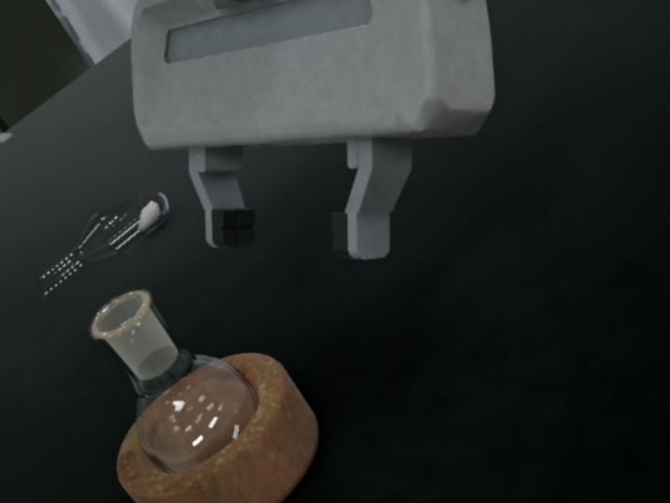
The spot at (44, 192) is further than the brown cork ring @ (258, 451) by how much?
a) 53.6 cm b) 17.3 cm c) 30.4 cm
a
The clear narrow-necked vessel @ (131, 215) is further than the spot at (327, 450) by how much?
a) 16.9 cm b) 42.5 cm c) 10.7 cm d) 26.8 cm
d
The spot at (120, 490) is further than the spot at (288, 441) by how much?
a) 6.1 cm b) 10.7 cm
a
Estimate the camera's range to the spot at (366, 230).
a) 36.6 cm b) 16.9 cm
a
